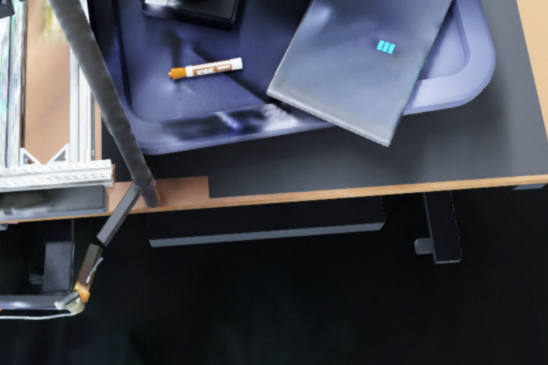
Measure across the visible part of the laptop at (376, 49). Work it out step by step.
Physical size ≈ 21.2 cm
Opposite edges: (302, 17), (422, 69)
Apparent size = √((422 − 302)² + (69 − 17)²) = 131 px
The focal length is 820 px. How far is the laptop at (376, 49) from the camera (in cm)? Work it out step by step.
Distance = focal length × physical size / apparent size = 820 × 21.2 / 131 = 132.7 cm
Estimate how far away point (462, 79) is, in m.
1.353
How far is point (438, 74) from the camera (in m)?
1.377
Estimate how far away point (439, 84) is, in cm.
134.8
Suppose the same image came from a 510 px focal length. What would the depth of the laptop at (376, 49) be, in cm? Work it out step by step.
Distance = focal length × physical size / apparent size = 510 × 21.2 / 131 = 82.5 cm
